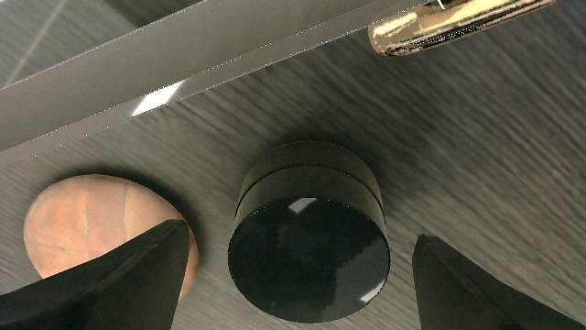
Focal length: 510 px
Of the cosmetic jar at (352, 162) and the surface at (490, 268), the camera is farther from the surface at (490, 268).
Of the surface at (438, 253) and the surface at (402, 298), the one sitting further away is the surface at (402, 298).
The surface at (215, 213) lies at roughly 0.173m from the camera.
